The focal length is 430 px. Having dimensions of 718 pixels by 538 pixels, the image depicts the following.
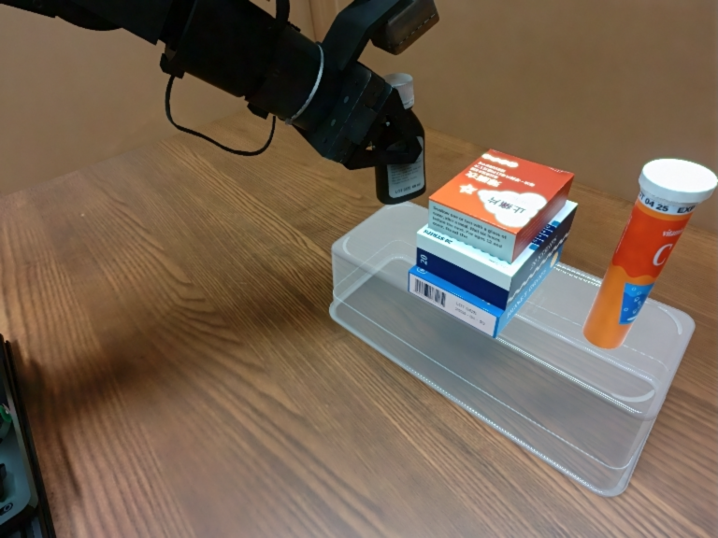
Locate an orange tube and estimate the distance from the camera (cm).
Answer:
(667,222), 23.4 cm

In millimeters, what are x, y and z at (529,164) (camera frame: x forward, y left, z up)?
(336, -134, 82)

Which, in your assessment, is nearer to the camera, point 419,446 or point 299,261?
point 419,446

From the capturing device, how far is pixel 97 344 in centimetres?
48.4

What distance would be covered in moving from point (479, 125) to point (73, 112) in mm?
723

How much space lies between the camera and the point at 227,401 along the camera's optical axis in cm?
41.7

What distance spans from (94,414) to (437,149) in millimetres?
632

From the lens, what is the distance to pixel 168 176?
0.76 meters

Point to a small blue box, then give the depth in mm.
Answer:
[461,309], 332 mm

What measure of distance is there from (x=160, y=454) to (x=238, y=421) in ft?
0.23

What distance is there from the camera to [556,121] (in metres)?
0.63

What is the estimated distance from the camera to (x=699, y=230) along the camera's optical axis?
1.795 ft

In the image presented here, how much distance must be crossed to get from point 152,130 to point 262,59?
713mm

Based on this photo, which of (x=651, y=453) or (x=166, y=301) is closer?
(x=651, y=453)

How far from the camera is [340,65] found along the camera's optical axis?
30.1 centimetres

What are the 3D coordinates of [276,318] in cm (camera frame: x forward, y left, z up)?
(49.2, 9.5, -5.7)

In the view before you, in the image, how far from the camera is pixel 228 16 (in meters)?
0.25

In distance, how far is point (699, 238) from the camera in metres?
0.54

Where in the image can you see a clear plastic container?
(615, 392)

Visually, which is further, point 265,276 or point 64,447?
point 265,276
